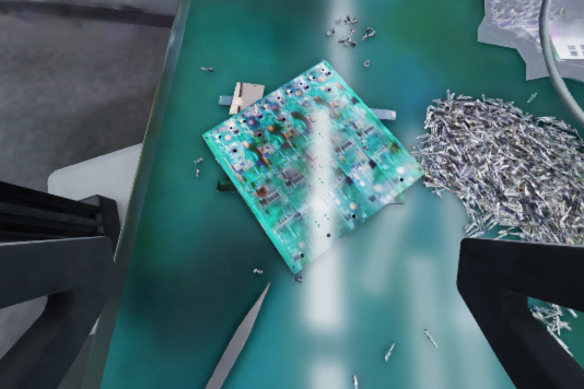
whats the distance gripper tips -> the tweezers at 214,381
A: 85.9 centimeters
B: 52.7 centimeters
C: 32.3 centimeters
D: 19.8 centimeters
=> D
Should the hand be moved left or right to match up with the flat plate at 243,90?
A: left
B: right
=> A
Estimate how much forward motion is left before the fingertips draw even with the green circuit board at 299,187.
A: 17.7 centimeters
B: 8.5 centimeters
C: 2.0 centimeters
D: 4.1 centimeters
=> A
fingertips to the flat plate at 243,90, forward component along the gripper's pointing direction only?
A: 22.4 centimeters
B: 34.6 centimeters
=> A
What is the projected distance from the fingertips to the point at 524,93 along the approach direction?
A: 22.6 centimeters
B: 13.8 centimeters
C: 36.9 centimeters
=> A
Say whether the green circuit board at 299,187 is left of the gripper.
A: Yes
B: No
=> B
